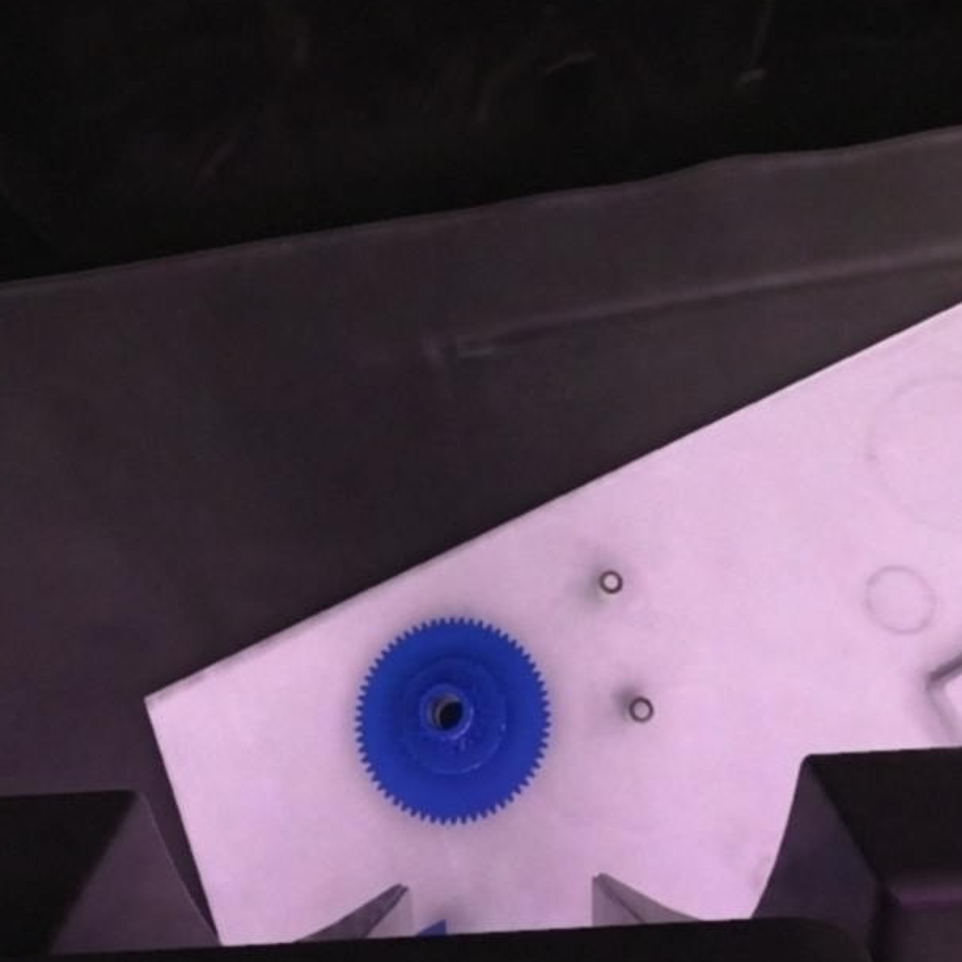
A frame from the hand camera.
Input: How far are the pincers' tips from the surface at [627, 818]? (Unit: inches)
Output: 5.0 inches
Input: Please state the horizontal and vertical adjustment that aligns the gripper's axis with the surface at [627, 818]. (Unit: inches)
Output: 1.7 inches right, then 3.0 inches down
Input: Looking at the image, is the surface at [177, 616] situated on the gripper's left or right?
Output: left
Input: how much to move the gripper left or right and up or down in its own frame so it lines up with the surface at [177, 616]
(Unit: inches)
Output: 4.3 inches left, then 1.4 inches down
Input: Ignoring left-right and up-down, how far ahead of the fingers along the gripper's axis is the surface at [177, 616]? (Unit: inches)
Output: 5.7 inches
